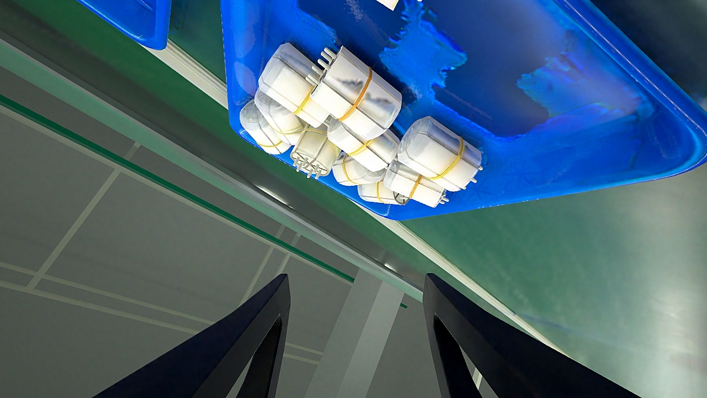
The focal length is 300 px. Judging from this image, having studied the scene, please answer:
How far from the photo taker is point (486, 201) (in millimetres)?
264

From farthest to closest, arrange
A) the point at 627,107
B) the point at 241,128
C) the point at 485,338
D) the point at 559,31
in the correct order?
the point at 241,128
the point at 627,107
the point at 559,31
the point at 485,338

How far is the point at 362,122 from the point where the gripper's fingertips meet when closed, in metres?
0.13

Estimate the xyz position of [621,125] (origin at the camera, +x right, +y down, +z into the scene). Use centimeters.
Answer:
(15.3, -4.2, 17.0)

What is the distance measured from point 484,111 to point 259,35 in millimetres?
173

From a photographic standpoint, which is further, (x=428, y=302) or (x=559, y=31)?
(x=559, y=31)

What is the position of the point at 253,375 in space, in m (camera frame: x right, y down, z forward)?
(-0.030, 0.053, 0.091)

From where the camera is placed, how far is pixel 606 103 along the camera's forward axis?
163mm

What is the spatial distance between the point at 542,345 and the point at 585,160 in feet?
0.57

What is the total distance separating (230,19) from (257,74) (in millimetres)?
91

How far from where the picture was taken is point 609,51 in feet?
0.37

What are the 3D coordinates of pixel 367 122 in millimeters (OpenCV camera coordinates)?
(9, -53, 205)

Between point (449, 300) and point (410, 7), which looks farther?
point (410, 7)

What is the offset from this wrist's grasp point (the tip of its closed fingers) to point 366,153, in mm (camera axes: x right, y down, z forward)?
(10, -71, 137)

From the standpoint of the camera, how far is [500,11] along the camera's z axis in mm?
142

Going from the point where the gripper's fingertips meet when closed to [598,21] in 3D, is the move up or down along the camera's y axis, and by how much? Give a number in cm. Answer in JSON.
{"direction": "up", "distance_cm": 9.6}

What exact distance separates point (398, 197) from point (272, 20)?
7.85 inches

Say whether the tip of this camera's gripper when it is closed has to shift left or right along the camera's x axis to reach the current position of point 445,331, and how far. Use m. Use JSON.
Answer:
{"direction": "right", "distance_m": 0.029}

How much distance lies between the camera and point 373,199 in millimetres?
346

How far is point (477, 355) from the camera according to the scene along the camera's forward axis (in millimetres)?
69

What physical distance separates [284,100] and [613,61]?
0.19m

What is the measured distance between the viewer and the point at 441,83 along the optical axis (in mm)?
194

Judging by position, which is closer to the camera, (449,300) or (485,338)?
(485,338)

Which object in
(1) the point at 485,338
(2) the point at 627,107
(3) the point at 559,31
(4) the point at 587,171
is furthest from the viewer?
(4) the point at 587,171

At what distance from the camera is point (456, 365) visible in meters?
0.09

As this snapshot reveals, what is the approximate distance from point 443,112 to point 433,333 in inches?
6.47

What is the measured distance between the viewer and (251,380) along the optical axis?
0.09 m
